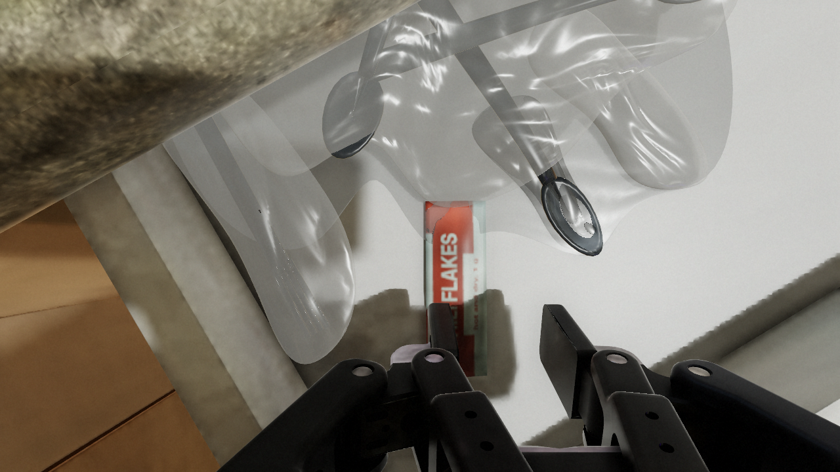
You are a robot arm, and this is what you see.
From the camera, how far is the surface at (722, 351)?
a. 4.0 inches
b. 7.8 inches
b
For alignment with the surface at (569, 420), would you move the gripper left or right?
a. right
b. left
a
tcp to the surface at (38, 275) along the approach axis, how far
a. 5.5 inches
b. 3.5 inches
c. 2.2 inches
c
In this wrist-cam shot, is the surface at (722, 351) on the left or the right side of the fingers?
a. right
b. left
a
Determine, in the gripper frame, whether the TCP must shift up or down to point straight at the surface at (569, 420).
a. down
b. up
a
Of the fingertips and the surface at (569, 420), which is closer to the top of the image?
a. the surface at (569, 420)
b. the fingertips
b
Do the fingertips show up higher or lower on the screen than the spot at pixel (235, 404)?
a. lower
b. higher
b
